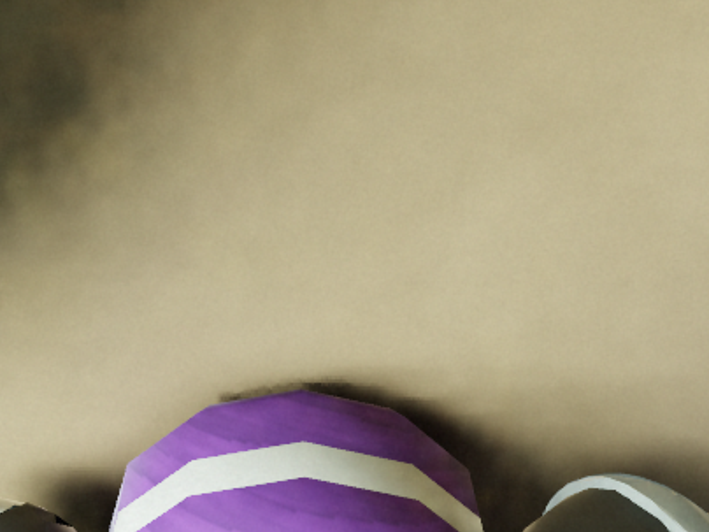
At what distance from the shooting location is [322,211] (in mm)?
74

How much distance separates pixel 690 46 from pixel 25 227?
56mm

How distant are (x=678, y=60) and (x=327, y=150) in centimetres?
2.8

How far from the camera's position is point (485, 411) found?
3.51 inches

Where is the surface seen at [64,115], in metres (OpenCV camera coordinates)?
(-0.023, -0.012, 0.067)

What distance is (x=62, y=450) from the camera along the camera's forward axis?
8.8 centimetres

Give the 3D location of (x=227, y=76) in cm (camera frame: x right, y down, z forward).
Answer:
(-1.0, -1.5, 6.6)

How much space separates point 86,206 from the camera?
0.072 metres

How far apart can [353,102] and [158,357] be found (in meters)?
0.032

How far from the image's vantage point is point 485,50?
6.7 cm

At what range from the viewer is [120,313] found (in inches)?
3.09

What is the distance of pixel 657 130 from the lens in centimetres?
7.2

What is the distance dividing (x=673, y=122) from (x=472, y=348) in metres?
0.027

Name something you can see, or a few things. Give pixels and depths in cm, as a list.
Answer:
- macaron (302, 518): 6.9 cm

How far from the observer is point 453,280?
7.9cm
